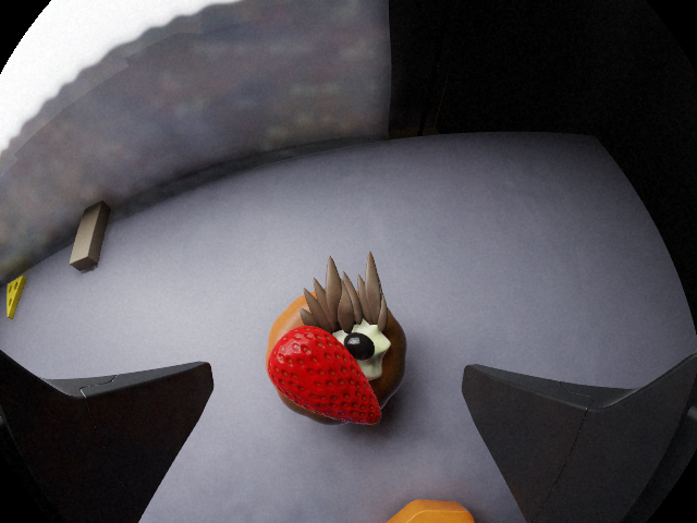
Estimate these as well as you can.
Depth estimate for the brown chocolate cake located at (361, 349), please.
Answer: 8.1 centimetres
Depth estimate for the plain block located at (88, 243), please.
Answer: 14.8 centimetres
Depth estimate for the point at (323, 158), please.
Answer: 19.6 centimetres
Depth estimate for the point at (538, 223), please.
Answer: 17.3 centimetres
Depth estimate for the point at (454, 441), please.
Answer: 11.2 centimetres
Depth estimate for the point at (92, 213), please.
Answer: 16.2 centimetres
